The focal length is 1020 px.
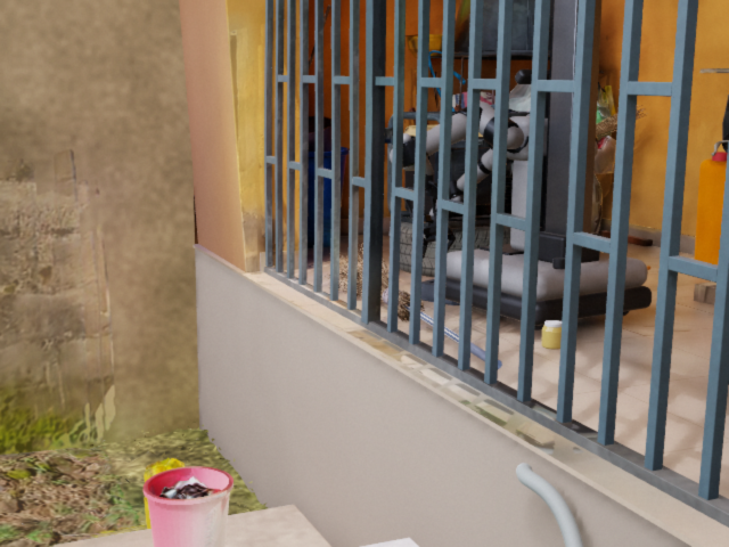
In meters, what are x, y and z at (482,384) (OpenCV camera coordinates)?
(0.285, 0.268, 2.456)

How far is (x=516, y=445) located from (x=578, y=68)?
79.5cm

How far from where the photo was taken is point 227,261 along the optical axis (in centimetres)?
423.4

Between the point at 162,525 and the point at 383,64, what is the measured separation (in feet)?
4.769

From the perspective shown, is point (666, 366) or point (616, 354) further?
point (616, 354)

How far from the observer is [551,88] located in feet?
6.963

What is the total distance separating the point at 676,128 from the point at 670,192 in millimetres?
112

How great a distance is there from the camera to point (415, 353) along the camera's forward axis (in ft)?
9.146

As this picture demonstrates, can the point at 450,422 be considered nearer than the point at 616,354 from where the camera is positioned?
No

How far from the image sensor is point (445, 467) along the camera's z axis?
8.179 feet

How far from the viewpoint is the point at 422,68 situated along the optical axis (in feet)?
8.785

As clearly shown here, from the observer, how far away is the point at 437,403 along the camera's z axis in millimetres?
2510

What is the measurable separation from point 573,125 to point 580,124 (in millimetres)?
19

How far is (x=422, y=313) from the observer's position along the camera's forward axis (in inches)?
120.56

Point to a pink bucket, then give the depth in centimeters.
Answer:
(180, 497), 289.6 centimeters

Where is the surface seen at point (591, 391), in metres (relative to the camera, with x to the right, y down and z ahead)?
(0.551, 0.286, 2.466)

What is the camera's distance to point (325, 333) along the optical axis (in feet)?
10.512

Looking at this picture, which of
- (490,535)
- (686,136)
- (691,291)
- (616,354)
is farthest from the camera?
(691,291)
